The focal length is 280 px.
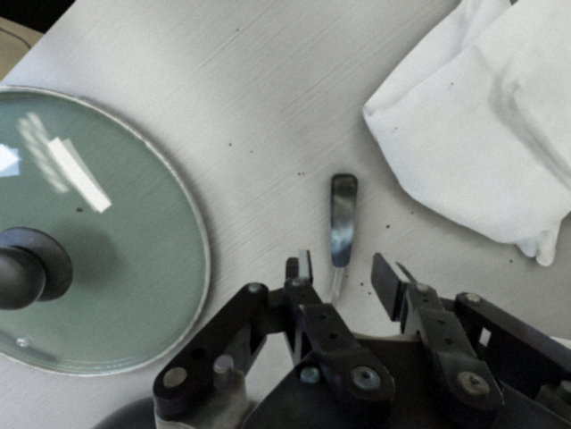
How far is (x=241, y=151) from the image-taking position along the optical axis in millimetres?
209

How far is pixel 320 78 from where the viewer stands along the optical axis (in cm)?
19.4

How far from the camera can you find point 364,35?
0.610ft

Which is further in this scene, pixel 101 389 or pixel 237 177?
pixel 101 389

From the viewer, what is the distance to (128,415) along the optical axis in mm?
240

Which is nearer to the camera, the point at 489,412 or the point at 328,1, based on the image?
the point at 489,412

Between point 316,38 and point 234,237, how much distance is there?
15.7cm

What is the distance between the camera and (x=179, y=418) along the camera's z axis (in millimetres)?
70

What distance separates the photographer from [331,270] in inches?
9.29

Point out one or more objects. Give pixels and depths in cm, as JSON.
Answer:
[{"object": "utensil", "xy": [341, 240], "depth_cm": 21.2}]

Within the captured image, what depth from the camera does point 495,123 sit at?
7.10 inches

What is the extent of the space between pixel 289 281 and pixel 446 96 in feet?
0.474

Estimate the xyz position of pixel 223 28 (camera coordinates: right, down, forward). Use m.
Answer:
(-0.042, -0.125, 0.186)

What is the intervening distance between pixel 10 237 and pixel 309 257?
20.8cm

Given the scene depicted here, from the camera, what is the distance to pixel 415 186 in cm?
19.4

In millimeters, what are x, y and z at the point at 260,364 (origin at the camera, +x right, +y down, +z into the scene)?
(-24, 144, 265)

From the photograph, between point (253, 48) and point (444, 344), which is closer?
point (444, 344)

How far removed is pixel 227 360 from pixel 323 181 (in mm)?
158
